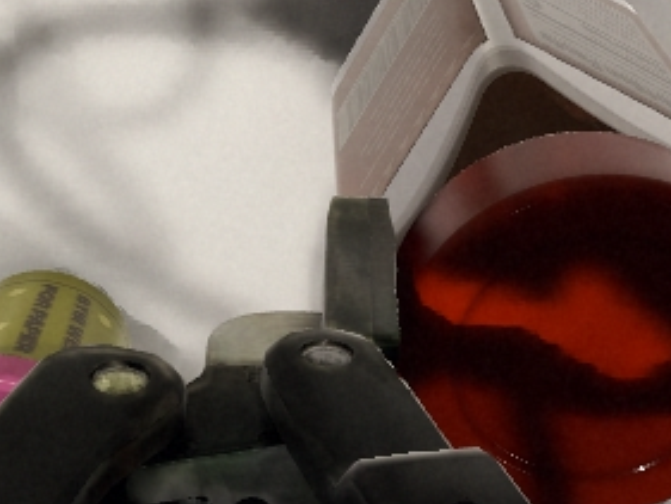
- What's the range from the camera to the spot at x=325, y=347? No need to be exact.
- The camera is separated from the spot at x=325, y=347 by 13 cm.
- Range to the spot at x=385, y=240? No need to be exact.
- The z-distance from the camera to the spot at x=385, y=240 is 16 cm.
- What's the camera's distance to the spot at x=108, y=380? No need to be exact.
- In camera coordinates, the spot at x=108, y=380 has a depth of 12 cm.
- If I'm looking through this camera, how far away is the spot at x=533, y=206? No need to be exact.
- The spot at x=533, y=206 is at a depth of 15 cm.
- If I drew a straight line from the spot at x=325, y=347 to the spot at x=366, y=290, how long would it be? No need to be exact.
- The straight-line distance between the spot at x=325, y=347 and the spot at x=366, y=290 is 2 cm.
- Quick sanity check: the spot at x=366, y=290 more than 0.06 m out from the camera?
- yes
